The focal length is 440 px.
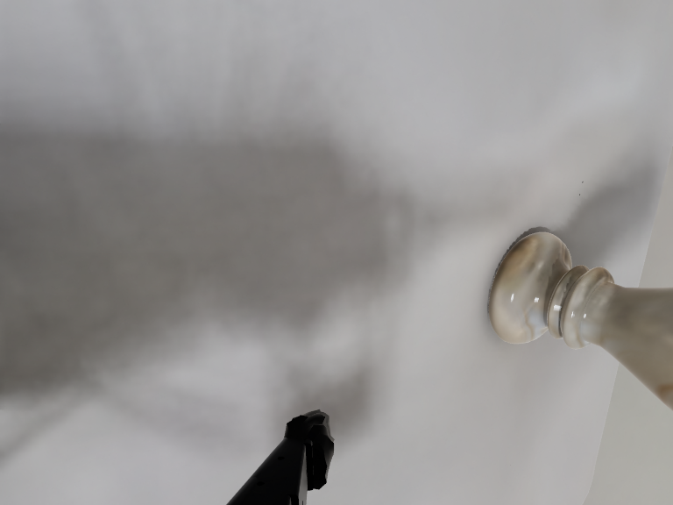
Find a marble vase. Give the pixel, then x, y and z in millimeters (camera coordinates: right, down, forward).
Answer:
[636,331], at (145, 38, 210)

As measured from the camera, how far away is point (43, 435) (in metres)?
0.14

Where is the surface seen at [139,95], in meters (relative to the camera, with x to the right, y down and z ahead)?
(-0.057, -0.045, 0.125)

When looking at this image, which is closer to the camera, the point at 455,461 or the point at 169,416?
the point at 169,416

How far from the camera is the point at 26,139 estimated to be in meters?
0.11

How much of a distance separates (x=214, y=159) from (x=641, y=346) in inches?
8.26

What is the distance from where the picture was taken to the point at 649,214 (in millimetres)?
385

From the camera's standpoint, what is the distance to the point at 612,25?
0.27 meters

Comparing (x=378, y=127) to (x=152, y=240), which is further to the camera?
(x=378, y=127)

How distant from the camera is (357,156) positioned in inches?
6.99

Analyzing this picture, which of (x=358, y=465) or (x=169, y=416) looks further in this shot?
(x=358, y=465)

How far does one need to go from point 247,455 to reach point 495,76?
21.1cm

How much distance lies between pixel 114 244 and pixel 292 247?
63 mm

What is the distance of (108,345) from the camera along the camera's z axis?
0.14 m

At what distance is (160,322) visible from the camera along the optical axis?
0.15 meters

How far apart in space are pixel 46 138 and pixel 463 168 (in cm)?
17.5

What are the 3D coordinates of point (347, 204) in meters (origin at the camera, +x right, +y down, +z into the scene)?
(0.005, -0.020, 0.181)

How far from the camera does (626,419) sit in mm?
728
